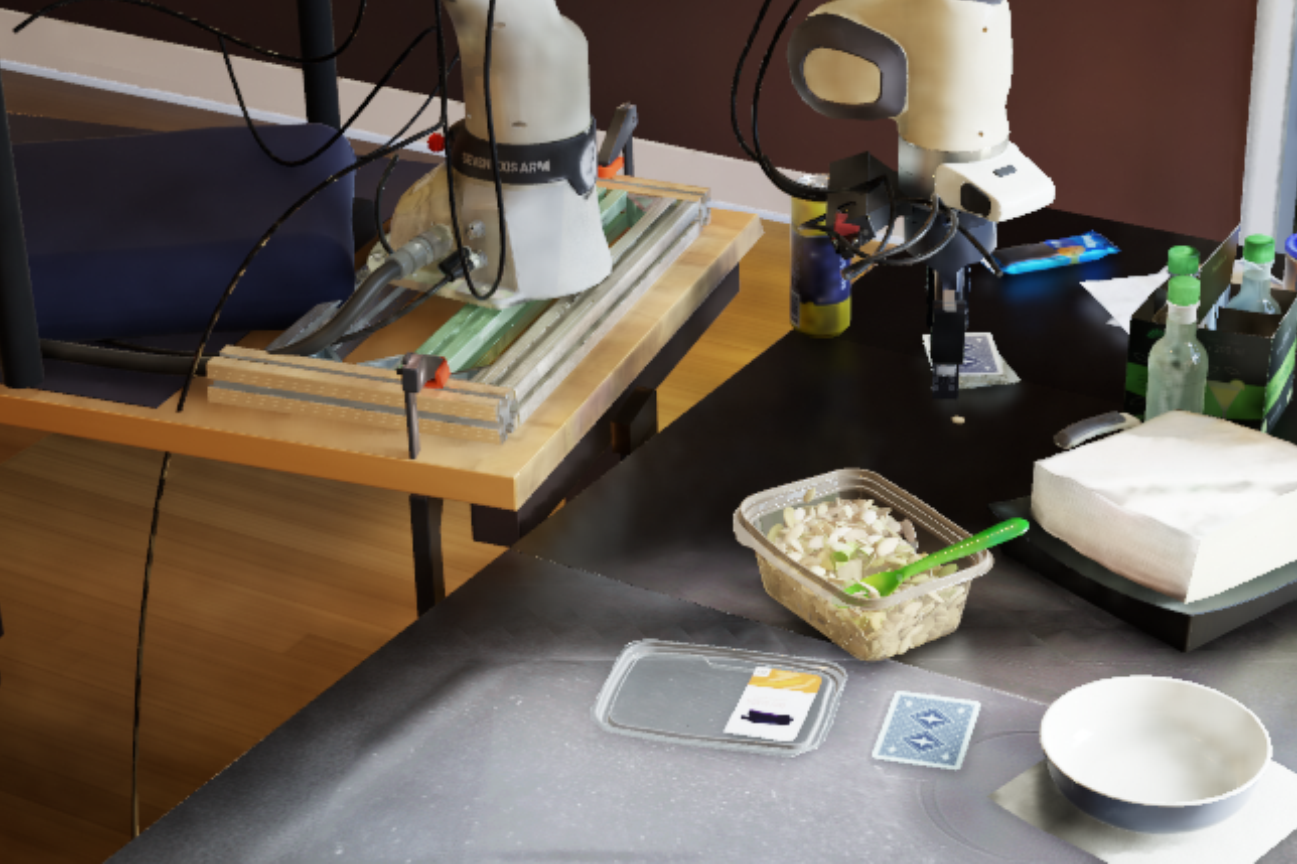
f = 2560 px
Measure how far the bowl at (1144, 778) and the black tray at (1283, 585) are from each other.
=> 0.26 m.
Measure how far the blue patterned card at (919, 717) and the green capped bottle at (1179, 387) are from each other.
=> 0.45 m.
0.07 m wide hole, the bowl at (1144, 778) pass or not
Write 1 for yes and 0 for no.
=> 0
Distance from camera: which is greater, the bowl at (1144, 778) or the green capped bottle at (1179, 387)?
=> The green capped bottle.
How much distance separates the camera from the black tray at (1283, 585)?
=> 1.94 m.
